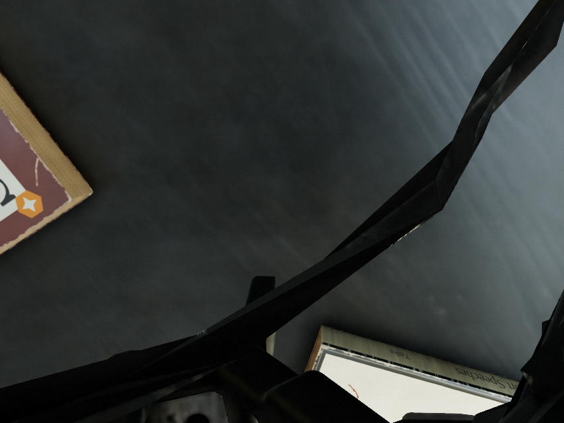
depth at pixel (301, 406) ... 86 mm
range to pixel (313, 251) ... 205 mm
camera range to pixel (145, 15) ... 181 mm
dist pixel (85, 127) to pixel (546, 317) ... 197 mm
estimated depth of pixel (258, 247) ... 206 mm
